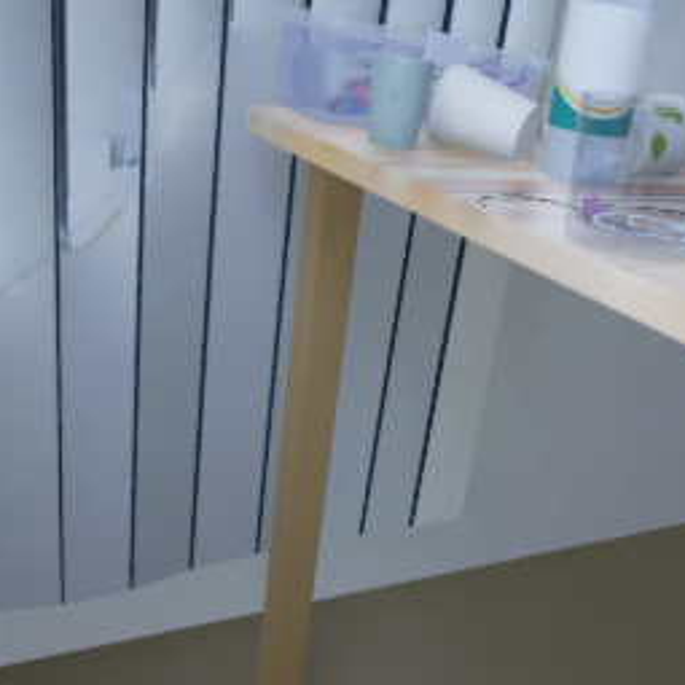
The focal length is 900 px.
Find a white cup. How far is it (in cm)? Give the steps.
Position in the image: (503, 124)
Opposite edges: (476, 152), (494, 80)
Apparent size = sqrt((494 - 476)^2 + (152 - 80)^2) = 74 px
True size: about 6.1 cm
Distance = focal length * true size / apparent size = 900 * 6.1 / 74 = 74.2 cm
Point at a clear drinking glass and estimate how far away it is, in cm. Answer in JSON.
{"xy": [616, 162], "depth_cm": 47.4}
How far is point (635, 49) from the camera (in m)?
0.65
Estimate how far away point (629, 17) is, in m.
0.64
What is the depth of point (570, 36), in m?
0.66
